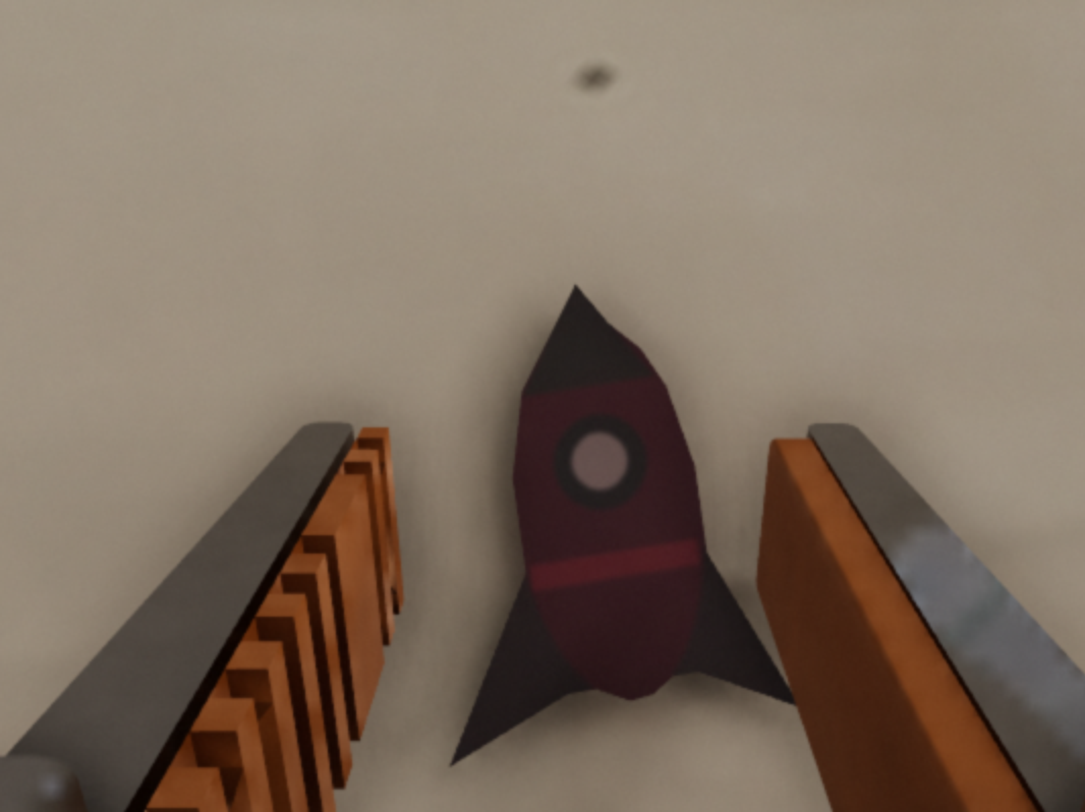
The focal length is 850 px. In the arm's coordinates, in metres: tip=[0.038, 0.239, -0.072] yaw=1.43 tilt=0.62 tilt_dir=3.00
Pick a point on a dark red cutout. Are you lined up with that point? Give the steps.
Dark red cutout: at (607, 540)
Where the gripper would land if lowered straight down: (579, 528)
Error right in the picture ≈ 0.003 m
Error up in the picture ≈ -0.002 m
Picture right, in the arm's axes = (cos(yaw), sin(yaw)) = (cos(1.43), sin(1.43)) = (0.140, 0.990)
Picture up, in the arm's axes = (-sin(yaw), cos(yaw)) = (-0.990, 0.140)
Move = error right × picture right + error up × picture up = 0.003 × (0.140, 0.990) + (-0.002) × (-0.990, 0.140) = (0.002, 0.003) m
Goal = tip + move = (0.038, 0.239) + (0.002, 0.003) = (0.040, 0.242) m
Distance to move = √(0.002² + 0.003²) = 0.004 m
Lined up (within 0.02 m)? 0.004 < 0.02, so yes
